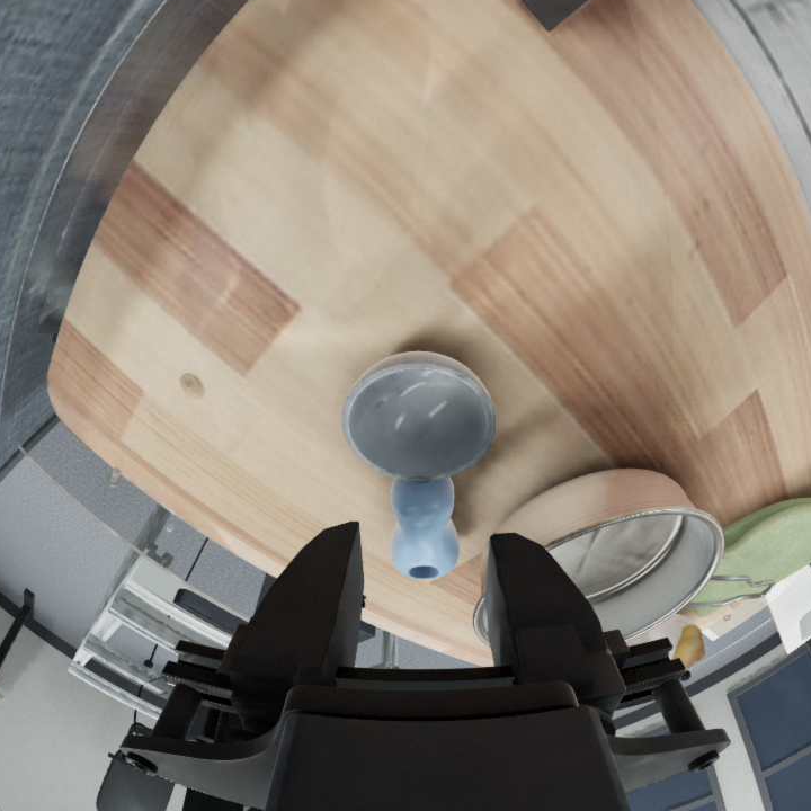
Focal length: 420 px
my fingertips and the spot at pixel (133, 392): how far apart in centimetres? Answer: 10.6 cm
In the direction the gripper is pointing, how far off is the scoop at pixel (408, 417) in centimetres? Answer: 2.4 cm
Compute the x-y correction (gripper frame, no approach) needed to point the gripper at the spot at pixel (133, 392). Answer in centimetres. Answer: Left 9.6 cm and up 3.7 cm
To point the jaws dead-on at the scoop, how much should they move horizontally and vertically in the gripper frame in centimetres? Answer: Left 0.4 cm and up 3.1 cm
